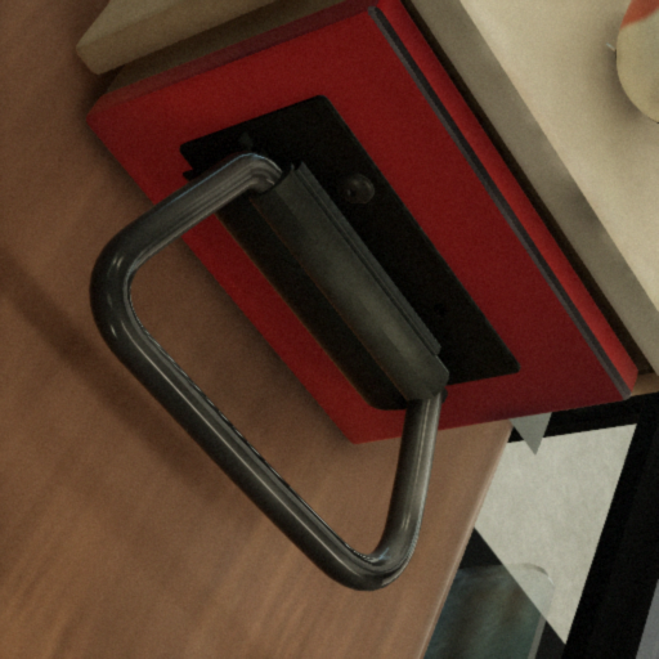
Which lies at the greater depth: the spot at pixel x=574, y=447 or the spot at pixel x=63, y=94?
The spot at pixel x=574, y=447
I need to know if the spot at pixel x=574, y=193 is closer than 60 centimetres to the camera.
Yes
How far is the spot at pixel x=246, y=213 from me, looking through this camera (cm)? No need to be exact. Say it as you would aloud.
Thirty-three centimetres
